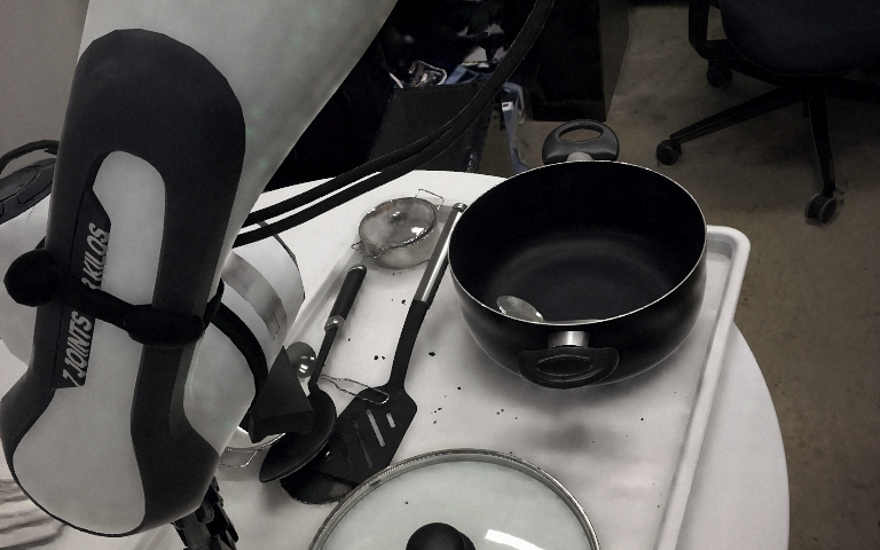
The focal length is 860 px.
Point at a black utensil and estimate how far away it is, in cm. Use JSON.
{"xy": [272, 470], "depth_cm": 78.7}
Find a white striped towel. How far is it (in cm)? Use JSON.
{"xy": [25, 534], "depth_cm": 79.4}
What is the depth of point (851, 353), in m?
1.649
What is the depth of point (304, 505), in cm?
77.0
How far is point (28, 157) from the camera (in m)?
1.609
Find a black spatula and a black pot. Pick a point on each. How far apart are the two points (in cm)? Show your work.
Black spatula: pixel (421, 299), depth: about 86.1 cm
Black pot: pixel (642, 244), depth: about 92.6 cm
Gap across the image: about 24.5 cm
Depth gap = 92.6 - 86.1 = 6.5 cm
Distance = sqrt(gap across the image^2 + depth gap^2) = sqrt(24.5^2 + 6.5^2) = 25.3 cm
